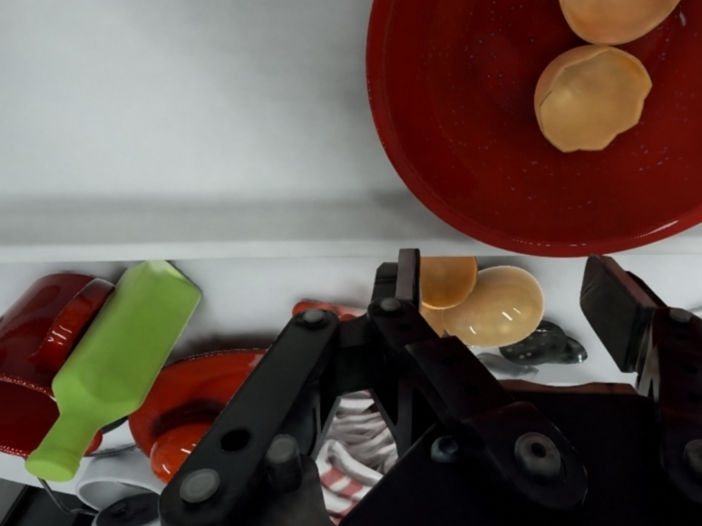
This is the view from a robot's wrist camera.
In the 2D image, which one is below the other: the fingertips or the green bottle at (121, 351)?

The green bottle at (121, 351).

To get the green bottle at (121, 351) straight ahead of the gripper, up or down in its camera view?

Down.

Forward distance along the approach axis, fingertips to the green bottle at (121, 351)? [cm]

5.7 centimetres.

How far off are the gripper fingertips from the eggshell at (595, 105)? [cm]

9.6 centimetres.

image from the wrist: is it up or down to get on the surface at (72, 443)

Down.

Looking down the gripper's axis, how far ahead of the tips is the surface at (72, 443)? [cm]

1.9 centimetres.

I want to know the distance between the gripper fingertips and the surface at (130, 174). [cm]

20.6 centimetres.

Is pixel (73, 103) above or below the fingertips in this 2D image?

Above.

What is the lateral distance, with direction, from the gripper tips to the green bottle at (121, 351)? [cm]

Left by 18.4 centimetres.

